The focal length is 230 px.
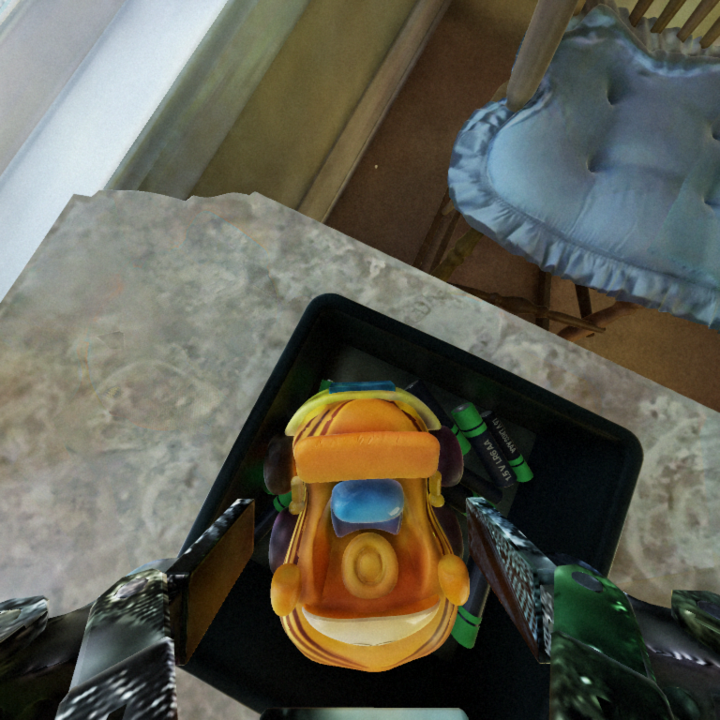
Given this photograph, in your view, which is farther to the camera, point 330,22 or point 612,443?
point 330,22

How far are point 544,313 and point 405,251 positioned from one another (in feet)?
1.495

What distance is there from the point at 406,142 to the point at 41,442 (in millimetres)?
1127

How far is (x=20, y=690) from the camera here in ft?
0.131

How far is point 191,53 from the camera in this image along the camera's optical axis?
234 mm

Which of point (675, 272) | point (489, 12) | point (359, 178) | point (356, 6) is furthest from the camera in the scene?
point (489, 12)

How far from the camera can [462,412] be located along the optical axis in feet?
0.451

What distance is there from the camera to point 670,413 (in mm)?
159

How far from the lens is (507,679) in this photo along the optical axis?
110 mm

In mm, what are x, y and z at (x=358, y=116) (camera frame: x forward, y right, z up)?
(672, -4, 701)

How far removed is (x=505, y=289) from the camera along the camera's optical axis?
2.524 ft

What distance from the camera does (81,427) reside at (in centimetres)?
15.4

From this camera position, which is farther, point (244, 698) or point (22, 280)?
point (22, 280)

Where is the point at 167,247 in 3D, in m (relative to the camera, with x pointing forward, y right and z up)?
(0.168, -0.139, 0.081)

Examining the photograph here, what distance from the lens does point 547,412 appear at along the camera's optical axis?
0.115 m

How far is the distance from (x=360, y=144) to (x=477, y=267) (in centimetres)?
55.9

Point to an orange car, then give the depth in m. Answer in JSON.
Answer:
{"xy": [359, 453], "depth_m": 0.075}

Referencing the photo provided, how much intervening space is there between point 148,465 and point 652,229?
565mm

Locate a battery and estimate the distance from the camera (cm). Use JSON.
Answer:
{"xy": [487, 488], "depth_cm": 13.6}
